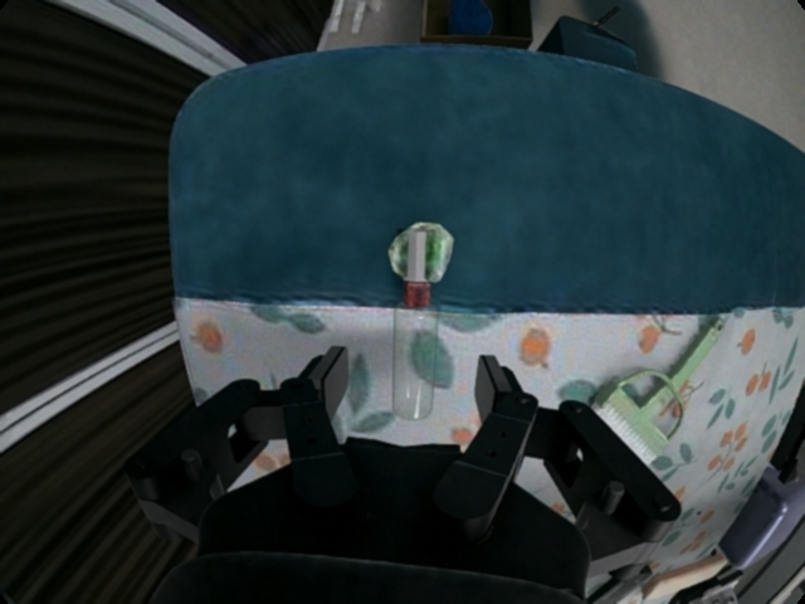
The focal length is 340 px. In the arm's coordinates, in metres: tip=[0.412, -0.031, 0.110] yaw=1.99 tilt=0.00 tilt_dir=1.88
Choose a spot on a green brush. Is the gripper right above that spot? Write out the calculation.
Green brush: at (630, 419)
Spot straight below the gripper: (415, 338)
Error right in the picture ≈ 0.173 m
Error up in the picture ≈ -0.064 m
Picture right, in the arm's axes = (cos(yaw), sin(yaw)) = (cos(1.99), sin(1.99)) = (-0.407, 0.913)
Picture up, in the arm's axes = (-sin(yaw), cos(yaw)) = (-0.913, -0.407)
Move = error right · picture right + error up · picture up = 0.173 · (-0.407, 0.913) + (-0.064) · (-0.913, -0.407) = (-0.012, 0.184) m
New position = tip + move = (0.412, -0.031) + (-0.012, 0.184) = (0.400, 0.153) m
Length of the move = √((-0.012)² + 0.184²) = 0.184 m
Lined up (within 0.02 m)? 0.184 ≥ 0.02, so no
